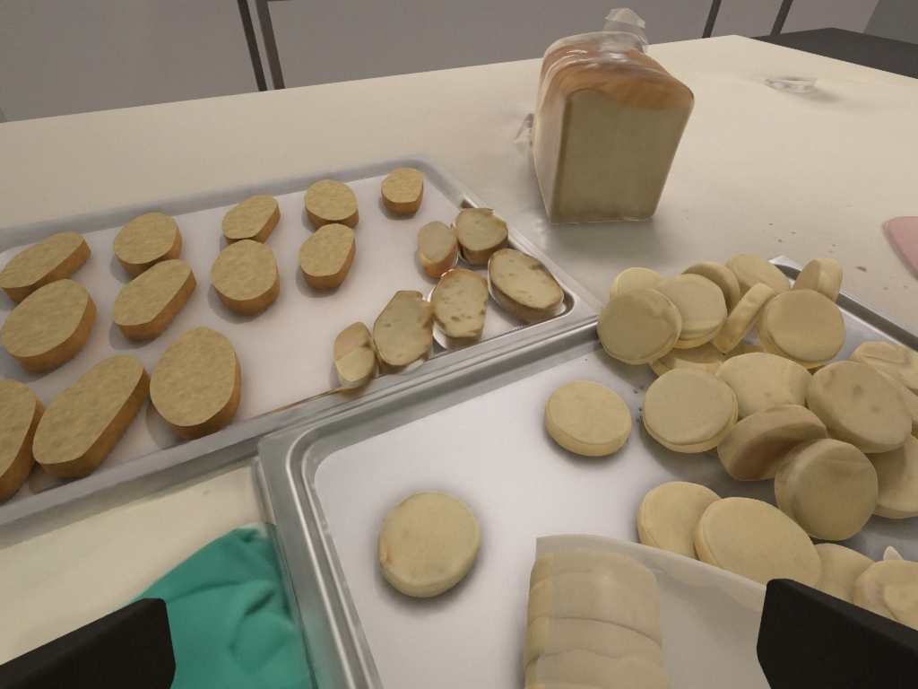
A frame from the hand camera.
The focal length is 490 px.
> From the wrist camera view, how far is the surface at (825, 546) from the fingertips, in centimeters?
The gap is 25.4 centimeters.
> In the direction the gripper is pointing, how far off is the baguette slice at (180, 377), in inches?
About 9.5 inches along the axis.
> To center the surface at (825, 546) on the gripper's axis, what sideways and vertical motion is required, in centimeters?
Move 18.0 centimeters right and 9.6 centimeters down.
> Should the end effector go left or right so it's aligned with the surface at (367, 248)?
Easy: left.
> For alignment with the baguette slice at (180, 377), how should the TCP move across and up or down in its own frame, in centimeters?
Move 18.1 centimeters left and 3.6 centimeters down.
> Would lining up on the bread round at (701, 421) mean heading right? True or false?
true
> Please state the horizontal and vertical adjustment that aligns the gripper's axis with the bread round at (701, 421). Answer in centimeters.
You'd move 13.9 centimeters right and 5.1 centimeters down.
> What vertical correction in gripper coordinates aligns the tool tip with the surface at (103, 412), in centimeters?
You'd move 5.0 centimeters down.
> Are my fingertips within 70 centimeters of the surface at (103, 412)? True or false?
true
